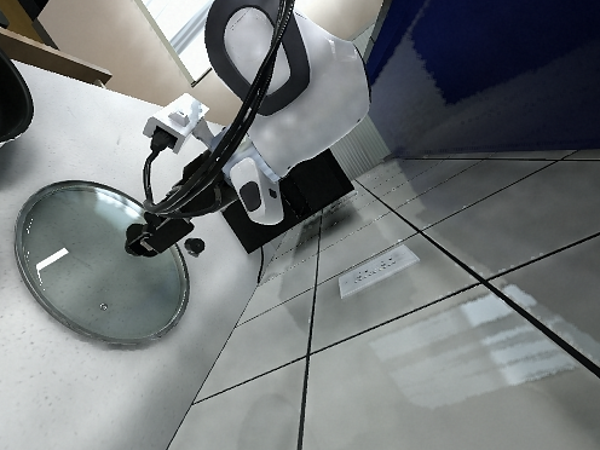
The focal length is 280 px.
Pixel (370, 3) lies at roughly 1659 mm from the camera.
The range from the camera to the cupboard door @ (373, 46) is 745 mm.
Weighing pixel (535, 5) against pixel (398, 126) for camera distance, the nearer is pixel (535, 5).
